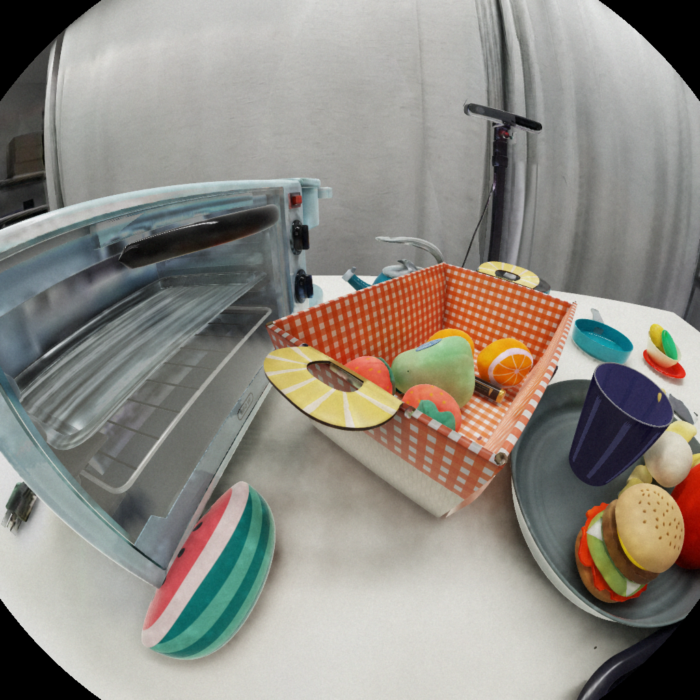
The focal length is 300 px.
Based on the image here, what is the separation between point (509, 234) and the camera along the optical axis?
100.3 centimetres

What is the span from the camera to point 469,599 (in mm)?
122

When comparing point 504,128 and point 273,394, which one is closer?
point 273,394

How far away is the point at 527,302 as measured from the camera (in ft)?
0.96

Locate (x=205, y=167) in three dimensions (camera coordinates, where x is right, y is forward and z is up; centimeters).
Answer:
(-53.5, 85.9, 67.7)

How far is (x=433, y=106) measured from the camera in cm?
74.1

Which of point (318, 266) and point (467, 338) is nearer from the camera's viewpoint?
point (467, 338)

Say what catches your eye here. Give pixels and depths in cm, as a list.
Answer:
- teal frying pan (612, 343): 37.0 cm
- small cream bowl (663, 364): 29.0 cm
- purple cup (621, 390): 17.6 cm
- watermelon slice plushy (206, 565): 10.3 cm
- toy burger (614, 541): 9.3 cm

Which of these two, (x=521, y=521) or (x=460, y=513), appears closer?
(x=521, y=521)

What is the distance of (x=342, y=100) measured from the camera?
2.444 feet

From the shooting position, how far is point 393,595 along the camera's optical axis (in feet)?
0.43

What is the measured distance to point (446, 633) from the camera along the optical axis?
0.345 ft

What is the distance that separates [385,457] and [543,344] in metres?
0.24

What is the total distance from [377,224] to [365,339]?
82.8cm

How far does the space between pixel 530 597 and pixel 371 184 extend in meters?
1.07

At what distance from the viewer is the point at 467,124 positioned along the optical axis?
2.459ft

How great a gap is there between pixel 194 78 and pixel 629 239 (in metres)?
1.93

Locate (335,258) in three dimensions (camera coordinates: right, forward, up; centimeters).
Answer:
(-5.1, 104.7, 33.4)
